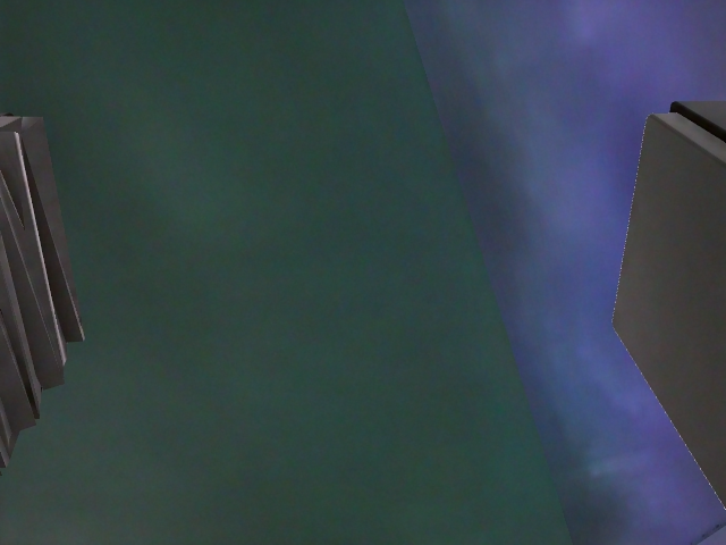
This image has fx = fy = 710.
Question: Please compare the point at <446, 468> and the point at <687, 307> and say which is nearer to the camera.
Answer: The point at <687, 307>

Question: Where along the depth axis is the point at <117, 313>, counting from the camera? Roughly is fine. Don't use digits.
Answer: Six inches

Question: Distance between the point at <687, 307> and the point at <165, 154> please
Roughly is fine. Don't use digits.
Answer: Four inches

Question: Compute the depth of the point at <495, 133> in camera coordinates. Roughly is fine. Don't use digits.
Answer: Five inches

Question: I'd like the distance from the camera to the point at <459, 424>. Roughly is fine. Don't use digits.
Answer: Six inches

